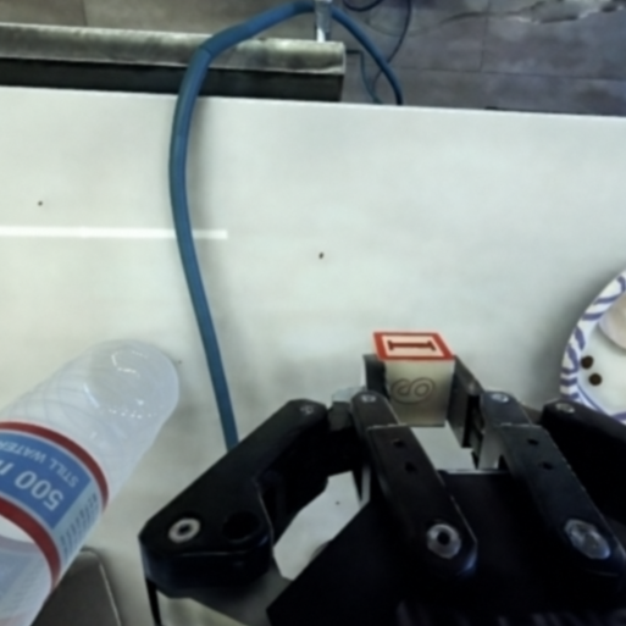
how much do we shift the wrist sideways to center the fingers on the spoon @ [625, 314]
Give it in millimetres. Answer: Right: 168 millimetres
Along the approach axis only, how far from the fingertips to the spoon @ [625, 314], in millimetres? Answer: 89 millimetres
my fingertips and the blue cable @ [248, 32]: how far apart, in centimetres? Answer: 22.3 centimetres
